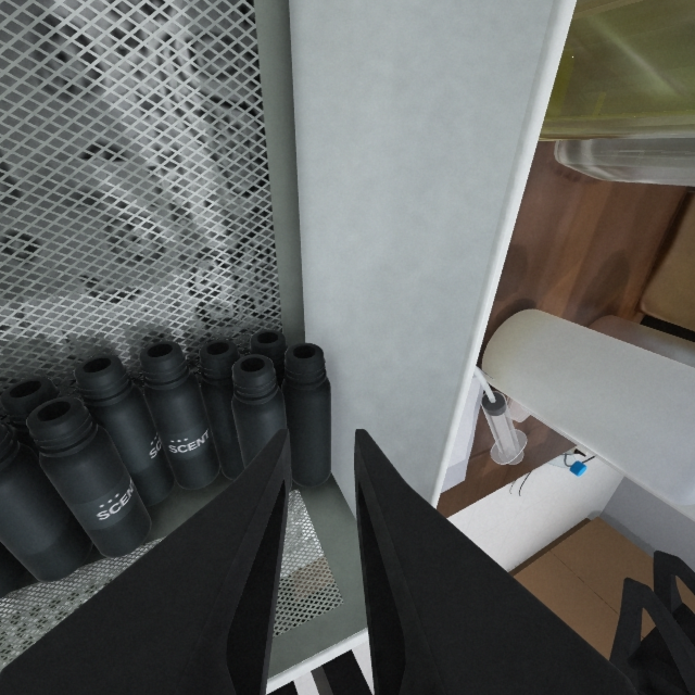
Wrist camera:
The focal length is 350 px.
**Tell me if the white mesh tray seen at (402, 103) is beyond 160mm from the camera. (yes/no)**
No

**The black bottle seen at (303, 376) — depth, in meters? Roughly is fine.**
The depth is 0.15m.

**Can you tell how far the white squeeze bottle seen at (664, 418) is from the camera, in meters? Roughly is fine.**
The camera is 0.20m from the white squeeze bottle seen at (664, 418).

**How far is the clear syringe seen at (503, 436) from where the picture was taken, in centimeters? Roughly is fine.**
It's 34cm away.

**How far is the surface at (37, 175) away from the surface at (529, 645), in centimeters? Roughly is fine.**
Roughly 17cm in a straight line.

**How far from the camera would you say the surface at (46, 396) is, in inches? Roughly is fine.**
I'd estimate 5in.

